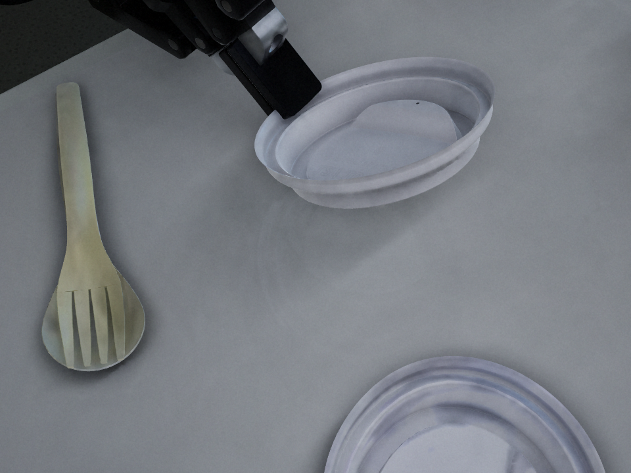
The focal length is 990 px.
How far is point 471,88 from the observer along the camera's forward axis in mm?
381

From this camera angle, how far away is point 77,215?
385mm

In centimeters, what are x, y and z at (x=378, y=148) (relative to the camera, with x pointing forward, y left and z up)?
(38.1, -2.4, 3.4)

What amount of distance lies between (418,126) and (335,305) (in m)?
0.077

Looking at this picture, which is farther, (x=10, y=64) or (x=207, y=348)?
(x=10, y=64)

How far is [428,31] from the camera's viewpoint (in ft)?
1.546

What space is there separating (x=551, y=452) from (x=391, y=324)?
7.6 cm

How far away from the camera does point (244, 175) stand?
1.369 feet

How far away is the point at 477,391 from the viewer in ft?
1.149

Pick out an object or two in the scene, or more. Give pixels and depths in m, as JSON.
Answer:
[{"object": "cream fork", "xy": [89, 259], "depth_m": 0.377}, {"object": "white cup lid", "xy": [437, 113], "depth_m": 0.379}]

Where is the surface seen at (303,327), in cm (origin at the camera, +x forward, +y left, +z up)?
(37.6, 0.4, -3.5)

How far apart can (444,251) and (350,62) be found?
0.366ft

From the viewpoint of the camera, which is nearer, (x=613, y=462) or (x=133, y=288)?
(x=613, y=462)

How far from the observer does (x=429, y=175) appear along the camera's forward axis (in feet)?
1.138

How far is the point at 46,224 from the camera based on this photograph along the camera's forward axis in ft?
1.311

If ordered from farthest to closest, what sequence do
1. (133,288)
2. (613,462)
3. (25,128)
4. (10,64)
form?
(10,64) → (25,128) → (133,288) → (613,462)

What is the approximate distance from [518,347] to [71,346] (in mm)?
166

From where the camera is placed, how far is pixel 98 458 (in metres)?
0.343
